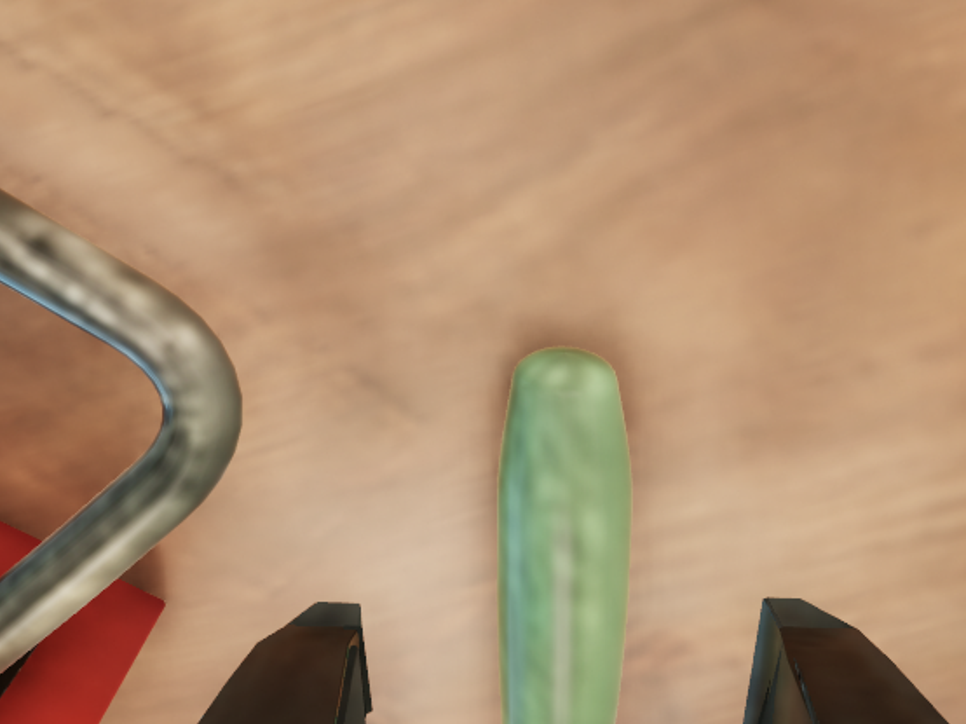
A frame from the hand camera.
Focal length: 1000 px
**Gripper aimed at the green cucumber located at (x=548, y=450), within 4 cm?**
Yes.

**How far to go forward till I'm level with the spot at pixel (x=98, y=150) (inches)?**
1.1 in.

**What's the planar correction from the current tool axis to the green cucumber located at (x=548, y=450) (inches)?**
0.1 in to the left; 1.0 in up.

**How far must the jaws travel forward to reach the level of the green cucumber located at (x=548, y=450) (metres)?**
0.011 m.

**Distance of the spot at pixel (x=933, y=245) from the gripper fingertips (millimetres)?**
78 mm.

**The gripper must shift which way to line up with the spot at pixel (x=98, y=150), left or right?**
Left.

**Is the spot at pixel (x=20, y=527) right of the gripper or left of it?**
Left.

